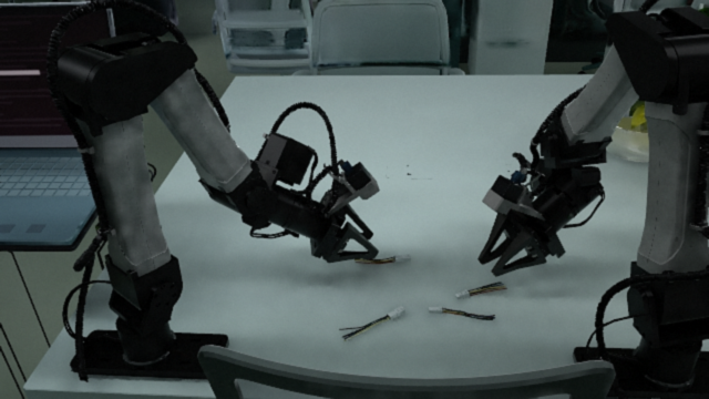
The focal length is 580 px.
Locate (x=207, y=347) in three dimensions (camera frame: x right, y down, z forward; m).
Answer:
(-0.150, 0.151, 0.588)

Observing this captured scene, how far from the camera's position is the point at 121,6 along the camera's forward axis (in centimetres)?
57.7

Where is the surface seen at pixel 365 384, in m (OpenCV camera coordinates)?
(0.010, 0.170, 0.532)

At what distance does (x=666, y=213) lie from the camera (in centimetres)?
63.2

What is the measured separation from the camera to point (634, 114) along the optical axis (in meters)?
1.072

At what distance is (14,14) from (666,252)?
0.994 metres

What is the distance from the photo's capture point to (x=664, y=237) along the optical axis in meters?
0.639

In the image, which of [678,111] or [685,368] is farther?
[685,368]

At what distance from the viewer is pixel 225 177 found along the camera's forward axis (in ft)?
2.429

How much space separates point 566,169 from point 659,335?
0.309 metres

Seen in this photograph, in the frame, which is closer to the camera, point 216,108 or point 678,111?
point 678,111

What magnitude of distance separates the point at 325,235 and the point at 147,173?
281mm

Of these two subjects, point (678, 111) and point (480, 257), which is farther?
point (480, 257)

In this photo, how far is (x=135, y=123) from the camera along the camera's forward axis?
0.620 m

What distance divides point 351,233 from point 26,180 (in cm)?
52.7

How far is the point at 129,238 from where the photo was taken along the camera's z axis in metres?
0.668

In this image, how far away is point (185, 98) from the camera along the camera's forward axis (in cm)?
65.9
